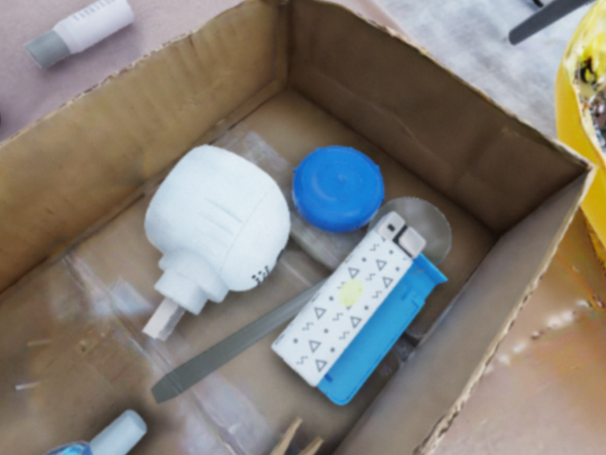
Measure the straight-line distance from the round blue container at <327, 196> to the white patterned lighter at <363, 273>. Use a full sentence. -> The 3D distance between the round blue container at <327, 196> and the white patterned lighter at <363, 273> comes to 0.050 m.
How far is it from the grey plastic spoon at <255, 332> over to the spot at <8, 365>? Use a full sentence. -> The grey plastic spoon at <255, 332> and the spot at <8, 365> sit about 0.112 m from each other.
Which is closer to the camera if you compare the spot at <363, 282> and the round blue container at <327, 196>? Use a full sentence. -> Measured from the camera, the closer of the spot at <363, 282> and the round blue container at <327, 196> is the spot at <363, 282>.
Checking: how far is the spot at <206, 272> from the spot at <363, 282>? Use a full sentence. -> The vector from the spot at <206, 272> to the spot at <363, 282> has a length of 0.067 m.
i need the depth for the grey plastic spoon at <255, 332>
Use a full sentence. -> Judging by eye, the grey plastic spoon at <255, 332> is 0.169 m from the camera.
